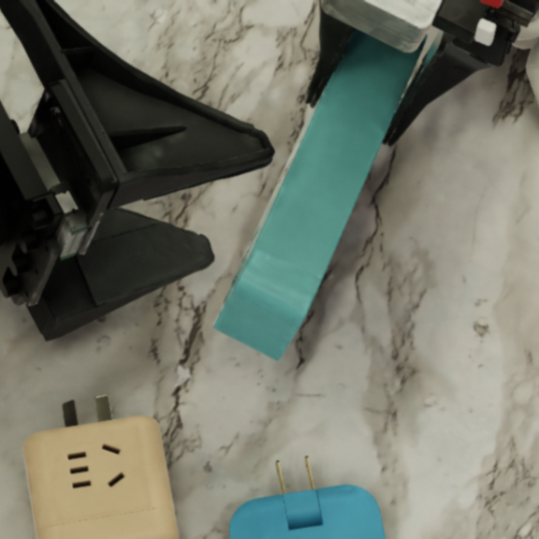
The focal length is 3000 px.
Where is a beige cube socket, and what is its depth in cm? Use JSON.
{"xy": [106, 467], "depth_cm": 123.6}
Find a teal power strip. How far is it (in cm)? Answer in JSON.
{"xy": [367, 92], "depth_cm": 126.8}
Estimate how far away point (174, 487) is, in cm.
129.5
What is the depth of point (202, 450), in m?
1.30
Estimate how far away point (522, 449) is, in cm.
131.1
